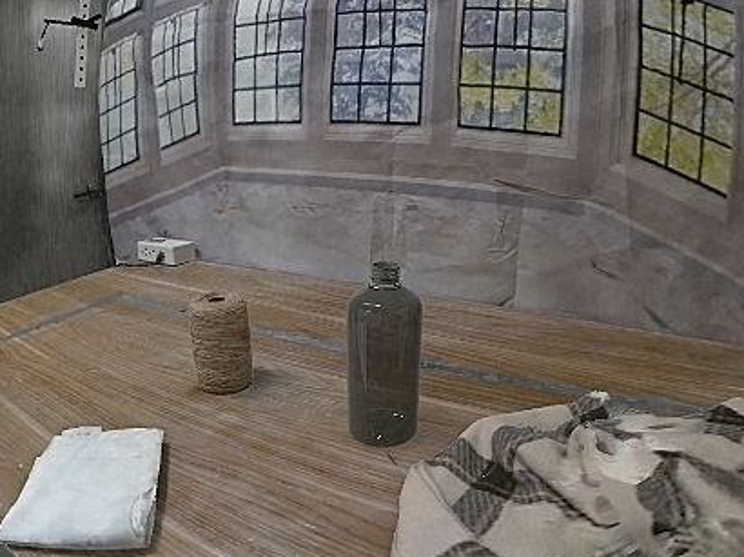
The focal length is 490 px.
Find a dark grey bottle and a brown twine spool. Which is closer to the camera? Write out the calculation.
Dark grey bottle: pixel (391, 396), depth ≈ 41.7 cm
Brown twine spool: pixel (229, 332), depth ≈ 50.6 cm
Compare the depths: 41.7 < 50.6
Answer: dark grey bottle
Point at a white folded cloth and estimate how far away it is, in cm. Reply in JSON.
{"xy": [77, 498], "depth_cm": 32.1}
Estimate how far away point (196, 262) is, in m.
1.093
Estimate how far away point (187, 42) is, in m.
0.949
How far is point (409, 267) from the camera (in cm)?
87.7
